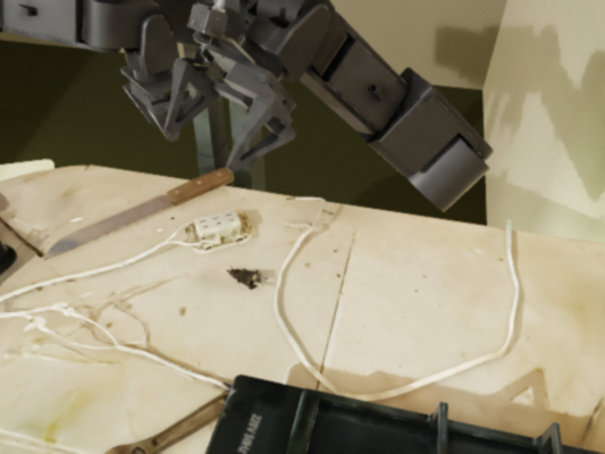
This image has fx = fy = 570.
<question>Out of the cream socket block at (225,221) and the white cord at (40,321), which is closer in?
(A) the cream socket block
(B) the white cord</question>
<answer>B</answer>
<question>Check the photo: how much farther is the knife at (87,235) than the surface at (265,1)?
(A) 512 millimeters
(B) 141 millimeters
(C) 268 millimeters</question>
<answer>C</answer>
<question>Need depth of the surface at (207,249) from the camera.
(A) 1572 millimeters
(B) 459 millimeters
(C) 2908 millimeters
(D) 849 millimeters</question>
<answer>D</answer>
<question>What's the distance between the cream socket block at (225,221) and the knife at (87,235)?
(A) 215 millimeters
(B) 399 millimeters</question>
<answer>A</answer>
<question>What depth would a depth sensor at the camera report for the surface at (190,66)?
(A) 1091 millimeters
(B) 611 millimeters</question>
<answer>B</answer>
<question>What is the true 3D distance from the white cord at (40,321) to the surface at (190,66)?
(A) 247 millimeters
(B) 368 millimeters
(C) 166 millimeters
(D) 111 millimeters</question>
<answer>B</answer>
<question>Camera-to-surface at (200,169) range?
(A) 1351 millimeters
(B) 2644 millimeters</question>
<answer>A</answer>
